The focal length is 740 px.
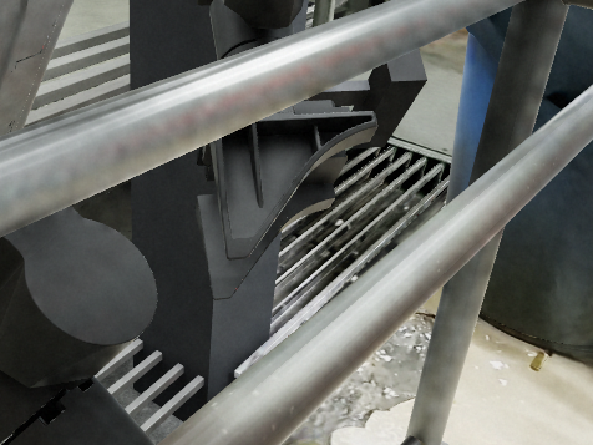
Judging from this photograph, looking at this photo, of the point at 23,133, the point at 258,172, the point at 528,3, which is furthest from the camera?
the point at 528,3

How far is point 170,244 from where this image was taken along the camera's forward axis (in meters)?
0.921

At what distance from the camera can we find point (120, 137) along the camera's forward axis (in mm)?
228

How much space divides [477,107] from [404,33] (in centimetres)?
70.7

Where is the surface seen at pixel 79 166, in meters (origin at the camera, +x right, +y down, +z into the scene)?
(-0.064, -0.017, 0.217)

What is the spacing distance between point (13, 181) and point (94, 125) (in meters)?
0.033

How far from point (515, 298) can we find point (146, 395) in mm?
532

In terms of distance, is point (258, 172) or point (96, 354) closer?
point (96, 354)

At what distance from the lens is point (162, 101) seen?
0.244 metres

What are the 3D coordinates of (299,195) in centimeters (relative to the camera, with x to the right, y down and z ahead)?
(0.2, -2.0, 53.5)

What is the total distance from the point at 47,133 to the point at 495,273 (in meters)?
0.935

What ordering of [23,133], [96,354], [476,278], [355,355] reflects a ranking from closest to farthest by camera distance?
1. [355,355]
2. [23,133]
3. [96,354]
4. [476,278]

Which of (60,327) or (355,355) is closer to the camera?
(355,355)

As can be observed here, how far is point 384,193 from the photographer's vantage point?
149.1 centimetres

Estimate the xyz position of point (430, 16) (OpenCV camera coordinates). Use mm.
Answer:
(65, -100, 366)

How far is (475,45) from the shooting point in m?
1.020

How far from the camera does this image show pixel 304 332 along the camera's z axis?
0.174 m

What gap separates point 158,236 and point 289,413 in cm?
78.9

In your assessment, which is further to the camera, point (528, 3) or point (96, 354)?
point (528, 3)

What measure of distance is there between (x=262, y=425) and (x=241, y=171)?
29.5 cm

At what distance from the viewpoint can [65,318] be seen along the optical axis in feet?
0.894

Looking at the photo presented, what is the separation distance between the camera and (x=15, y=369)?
293 mm

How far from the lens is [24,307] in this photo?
0.273m
